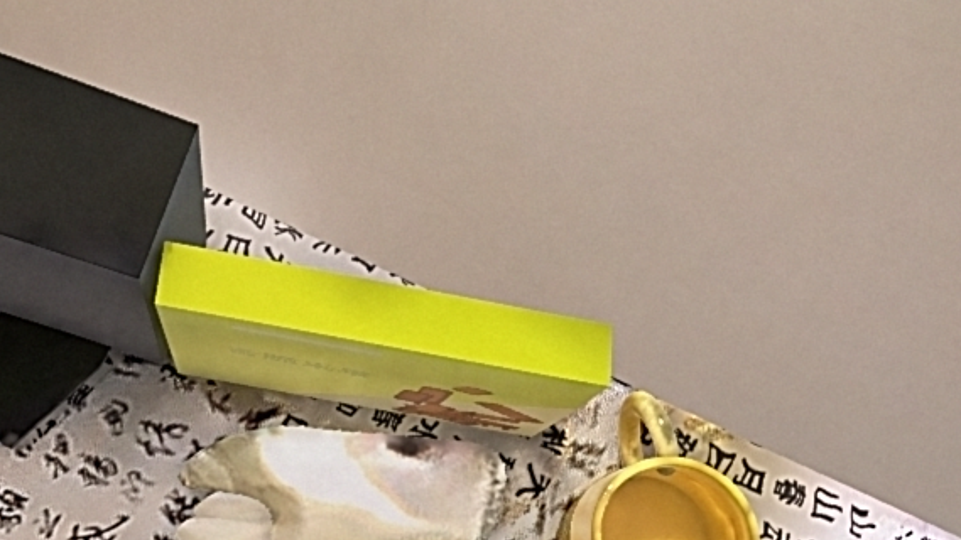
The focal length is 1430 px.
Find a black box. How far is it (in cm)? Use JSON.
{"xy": [98, 201], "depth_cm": 64.1}
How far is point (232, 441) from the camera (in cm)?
81.3
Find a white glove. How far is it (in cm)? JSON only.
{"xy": [304, 510], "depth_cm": 81.1}
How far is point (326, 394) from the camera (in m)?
0.836
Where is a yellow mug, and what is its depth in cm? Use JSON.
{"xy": [664, 513], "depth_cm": 86.7}
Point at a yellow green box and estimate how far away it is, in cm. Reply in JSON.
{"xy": [318, 309], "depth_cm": 66.8}
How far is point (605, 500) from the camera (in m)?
0.794
